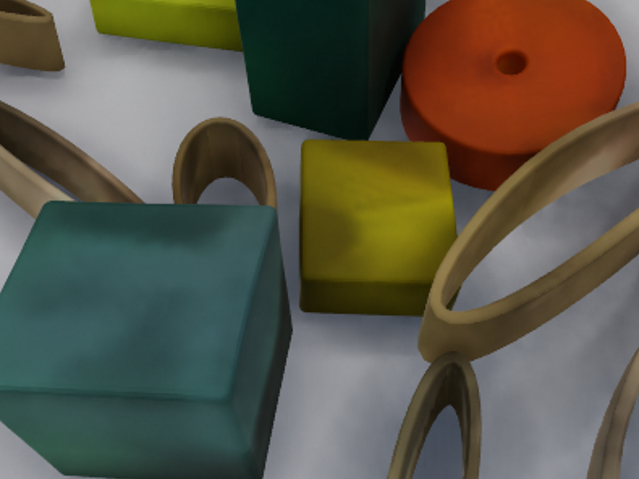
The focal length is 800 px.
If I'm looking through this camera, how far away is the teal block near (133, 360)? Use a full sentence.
The teal block near (133, 360) has a depth from the camera of 0.078 meters.
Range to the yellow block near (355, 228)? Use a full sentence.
In this image, the depth of the yellow block near (355, 228) is roughly 0.119 meters.
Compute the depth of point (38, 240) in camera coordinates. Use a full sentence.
Point (38, 240) has a depth from the camera of 0.088 meters.
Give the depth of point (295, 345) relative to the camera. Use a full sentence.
Seen from the camera, point (295, 345) lies at a depth of 0.119 meters.
